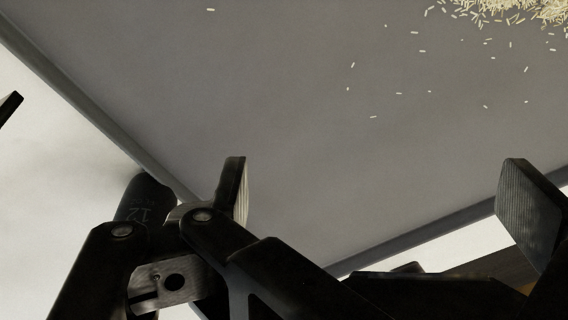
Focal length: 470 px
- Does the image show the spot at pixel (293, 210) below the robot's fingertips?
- Yes.
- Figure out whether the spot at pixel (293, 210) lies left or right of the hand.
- Left.
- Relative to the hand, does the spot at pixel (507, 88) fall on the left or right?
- Right.
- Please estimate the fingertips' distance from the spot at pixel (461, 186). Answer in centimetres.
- 44.6 centimeters.
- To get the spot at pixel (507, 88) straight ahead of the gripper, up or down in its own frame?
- Down.
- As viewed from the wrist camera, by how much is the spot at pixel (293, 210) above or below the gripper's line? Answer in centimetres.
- Down: 23.2 centimeters.
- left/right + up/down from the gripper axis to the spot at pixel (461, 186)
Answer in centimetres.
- Right: 18.1 centimeters, then down: 19.7 centimeters.
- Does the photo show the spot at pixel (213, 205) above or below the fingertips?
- Below.
